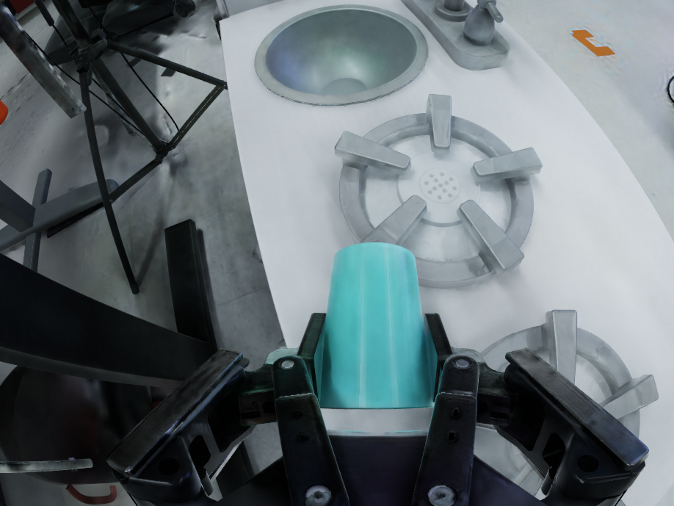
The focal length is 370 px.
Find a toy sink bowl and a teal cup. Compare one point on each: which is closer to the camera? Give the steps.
Toy sink bowl: at (376, 62), depth ≈ 36.9 cm
Teal cup: at (387, 369), depth ≈ 12.7 cm
Compare the depths: 12.7 < 36.9
Closer: teal cup
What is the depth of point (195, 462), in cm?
8.9
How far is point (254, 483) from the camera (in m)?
0.07
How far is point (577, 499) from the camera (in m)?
0.06
